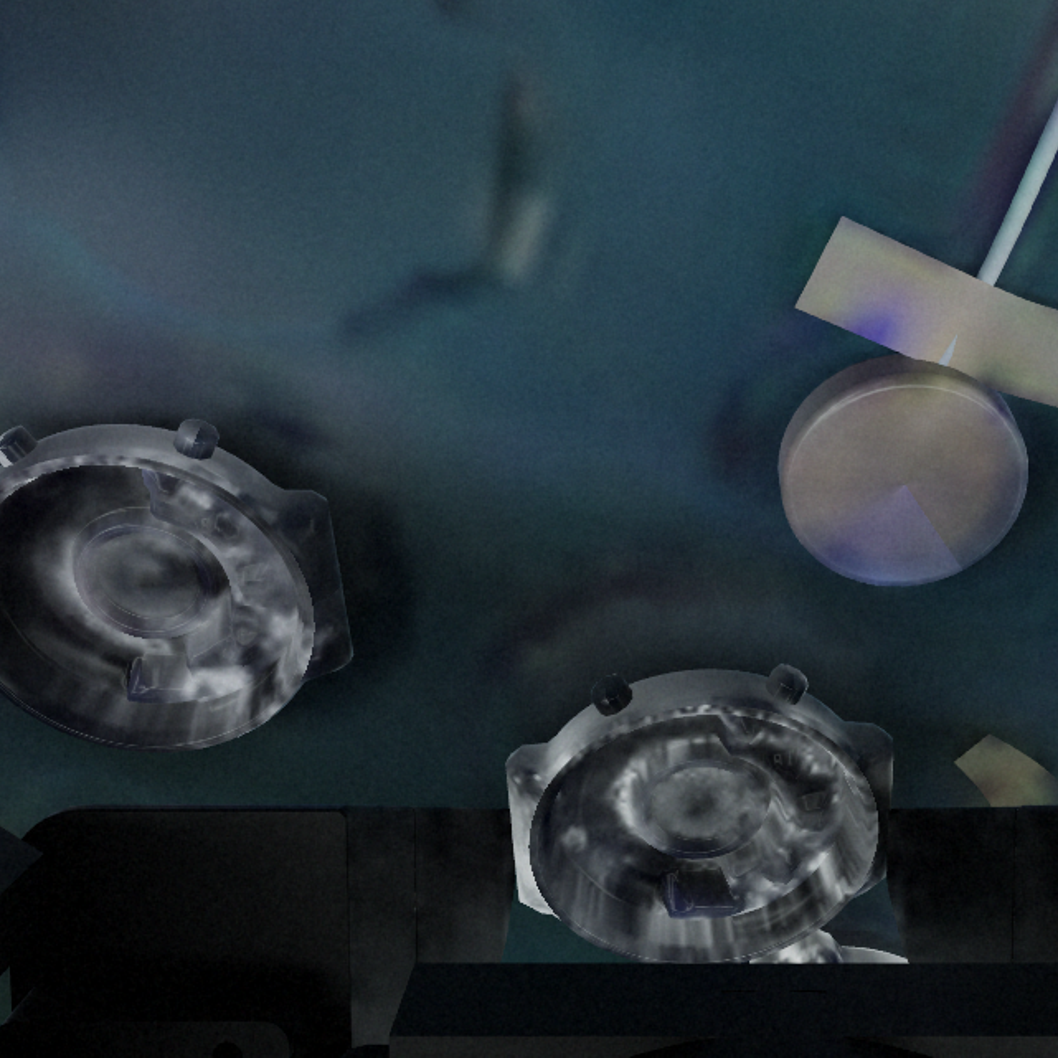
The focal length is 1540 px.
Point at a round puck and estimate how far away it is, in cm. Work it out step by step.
Position in the image: (885, 466)
Opposite edges: (784, 434), (1018, 512)
Size in pixels = √((1018 − 784)² + (512 − 434)²) = 247 px
True size ≈ 3.0 cm
Distance = focal length × true size ÷ size in pixels = 1540 × 3.0 ÷ 247 = 18.7 cm
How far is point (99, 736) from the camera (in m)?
0.196
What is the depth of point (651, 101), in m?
0.168
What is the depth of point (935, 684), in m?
0.207
